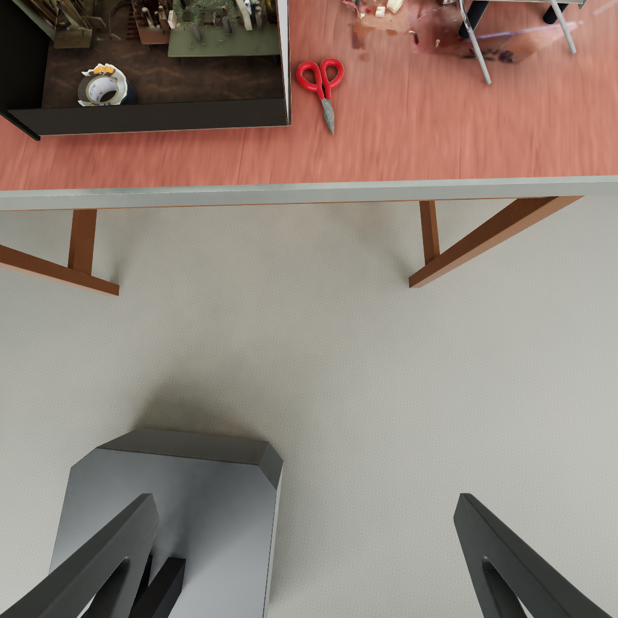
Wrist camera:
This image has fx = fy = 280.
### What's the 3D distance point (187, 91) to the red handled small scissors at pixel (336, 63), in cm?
About 20.3 cm

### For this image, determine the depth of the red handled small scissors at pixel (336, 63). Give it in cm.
About 37.9 cm

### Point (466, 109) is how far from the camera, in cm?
About 37.7 cm

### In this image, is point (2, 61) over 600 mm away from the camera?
No

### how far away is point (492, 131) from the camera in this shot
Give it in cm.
About 37.2 cm

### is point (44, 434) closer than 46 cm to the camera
No

